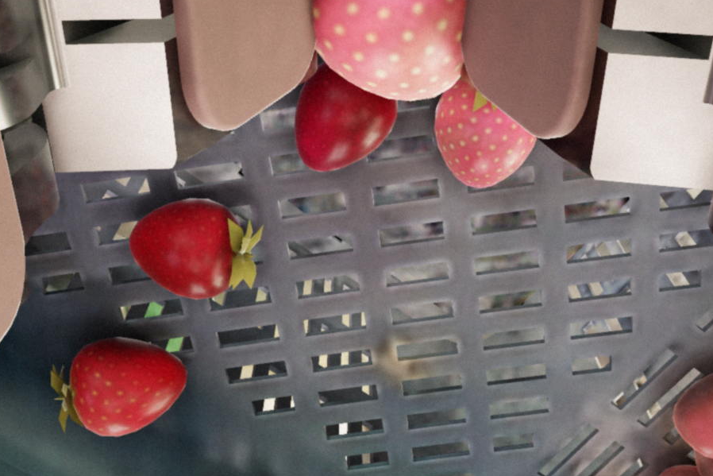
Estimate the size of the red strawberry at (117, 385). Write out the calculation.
Actual size ≈ 4.1 cm
Edge pixels: (58, 399), (186, 369)
Size in the image = sqrt((186 - 58)^2 + (399 - 369)^2) = 131 px
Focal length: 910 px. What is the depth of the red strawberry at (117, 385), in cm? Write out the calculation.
Distance from the camera = focal length * actual size / size in the image = 910 * 4.1 / 131 = 28.5 cm
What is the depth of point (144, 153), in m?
0.107
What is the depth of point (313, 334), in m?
0.308
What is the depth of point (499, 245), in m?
0.292
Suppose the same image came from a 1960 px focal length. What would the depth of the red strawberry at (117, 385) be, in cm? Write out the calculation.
Distance from the camera = focal length * actual size / size in the image = 1960 * 4.1 / 131 = 61.3 cm
